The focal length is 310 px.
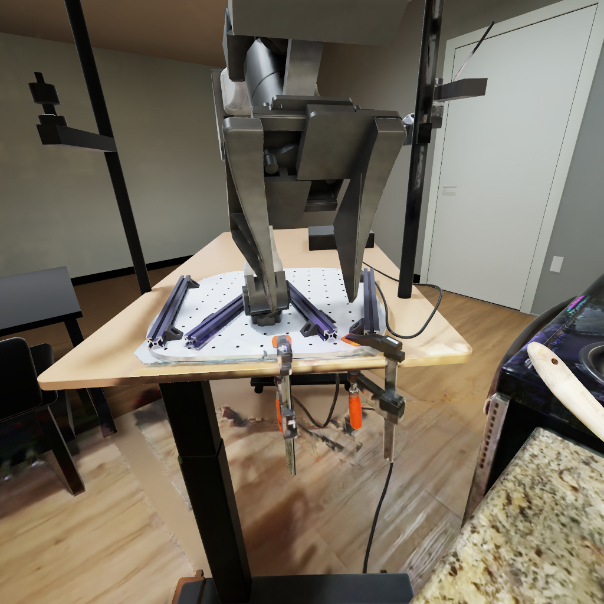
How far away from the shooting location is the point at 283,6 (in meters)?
0.15

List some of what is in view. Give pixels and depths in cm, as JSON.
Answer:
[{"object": "wooden spoon", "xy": [589, 414], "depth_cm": 25.0}]

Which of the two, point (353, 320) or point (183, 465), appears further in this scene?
point (183, 465)

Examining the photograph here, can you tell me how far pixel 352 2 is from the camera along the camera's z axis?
157 millimetres

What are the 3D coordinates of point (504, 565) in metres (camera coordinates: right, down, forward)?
(0.182, 0.237, 0.280)

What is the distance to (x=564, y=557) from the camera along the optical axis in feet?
0.93

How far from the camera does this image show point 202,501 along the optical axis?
68.3cm

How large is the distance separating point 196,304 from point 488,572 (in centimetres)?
61.6

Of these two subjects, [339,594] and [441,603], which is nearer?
[441,603]

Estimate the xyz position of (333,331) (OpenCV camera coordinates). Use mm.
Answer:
(52, 48, 515)

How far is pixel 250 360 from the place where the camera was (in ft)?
1.63

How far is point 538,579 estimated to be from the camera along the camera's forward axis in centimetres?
27.0

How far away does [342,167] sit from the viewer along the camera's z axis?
8.70 inches

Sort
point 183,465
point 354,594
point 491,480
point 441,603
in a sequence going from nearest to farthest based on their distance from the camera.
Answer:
point 441,603
point 491,480
point 183,465
point 354,594

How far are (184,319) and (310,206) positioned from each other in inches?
17.50

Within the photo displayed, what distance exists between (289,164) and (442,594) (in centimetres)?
37.2

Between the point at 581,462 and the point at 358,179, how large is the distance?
43.4 centimetres

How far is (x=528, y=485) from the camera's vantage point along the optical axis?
0.35m
